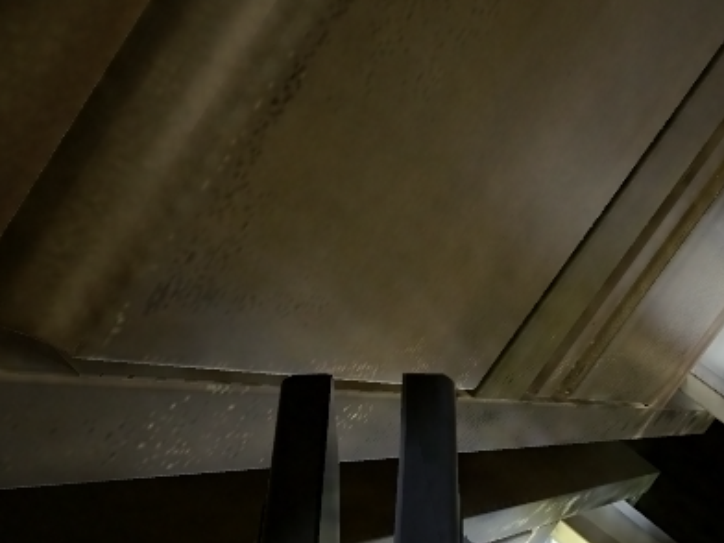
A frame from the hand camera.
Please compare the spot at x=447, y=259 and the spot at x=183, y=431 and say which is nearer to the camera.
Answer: the spot at x=183, y=431
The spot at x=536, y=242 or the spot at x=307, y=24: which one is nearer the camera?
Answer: the spot at x=307, y=24
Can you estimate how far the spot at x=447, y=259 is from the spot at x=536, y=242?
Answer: 42 mm
